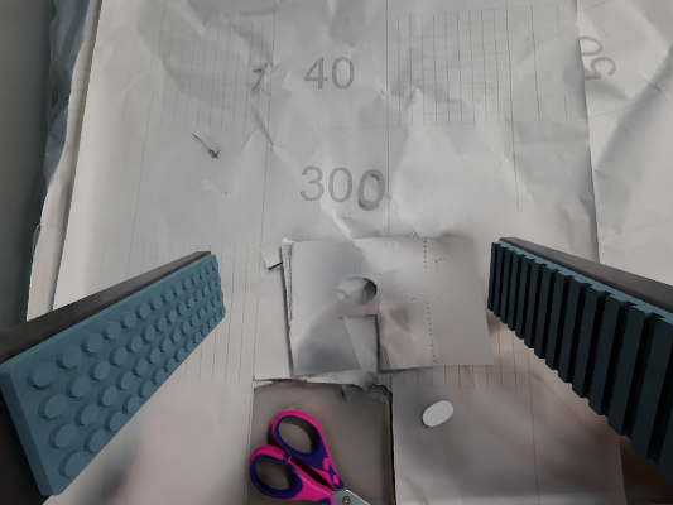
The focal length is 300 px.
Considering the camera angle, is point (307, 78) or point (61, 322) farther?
point (307, 78)

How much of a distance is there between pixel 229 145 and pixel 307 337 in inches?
6.66

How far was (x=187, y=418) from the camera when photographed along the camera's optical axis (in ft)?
0.710

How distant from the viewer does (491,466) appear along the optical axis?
0.203m

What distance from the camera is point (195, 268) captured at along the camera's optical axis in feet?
0.276

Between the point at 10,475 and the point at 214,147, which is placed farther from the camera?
the point at 214,147

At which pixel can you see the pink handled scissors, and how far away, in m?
[321,466], 0.201 m

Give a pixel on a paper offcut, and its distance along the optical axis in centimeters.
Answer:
(438,288), 22.3 centimeters

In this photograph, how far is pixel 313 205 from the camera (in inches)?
9.44

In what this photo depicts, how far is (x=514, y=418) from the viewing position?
20.7cm

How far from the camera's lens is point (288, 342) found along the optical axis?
22.3 cm

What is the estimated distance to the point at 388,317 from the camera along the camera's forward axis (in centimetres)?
22.1

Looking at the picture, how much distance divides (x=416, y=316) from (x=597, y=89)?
24.8 centimetres

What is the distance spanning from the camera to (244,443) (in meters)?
0.213

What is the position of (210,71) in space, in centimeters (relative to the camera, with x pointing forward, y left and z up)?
(26.3, 11.0, 15.8)

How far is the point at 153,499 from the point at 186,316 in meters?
0.218

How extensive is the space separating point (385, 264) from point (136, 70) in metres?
0.264

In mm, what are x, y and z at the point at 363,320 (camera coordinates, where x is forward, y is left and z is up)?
(224, -20, -51)
